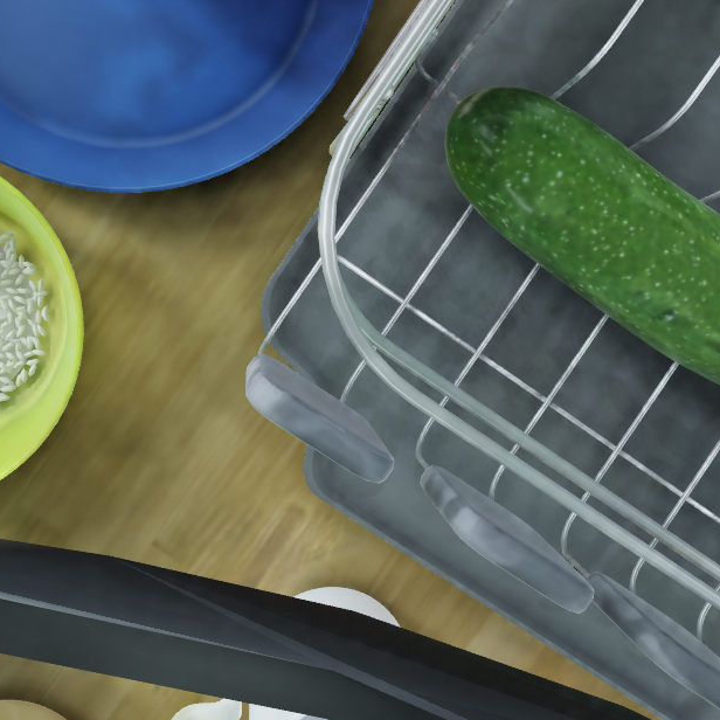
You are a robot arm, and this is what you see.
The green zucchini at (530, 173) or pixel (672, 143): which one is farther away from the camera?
Pixel (672, 143).

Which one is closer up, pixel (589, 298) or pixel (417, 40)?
Pixel (417, 40).

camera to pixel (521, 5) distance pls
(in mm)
Approx. 274mm.

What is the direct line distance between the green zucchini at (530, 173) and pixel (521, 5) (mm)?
Approx. 92mm.

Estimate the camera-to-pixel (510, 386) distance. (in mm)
Approx. 300mm.

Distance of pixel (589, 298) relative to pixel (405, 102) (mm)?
Approx. 95mm.

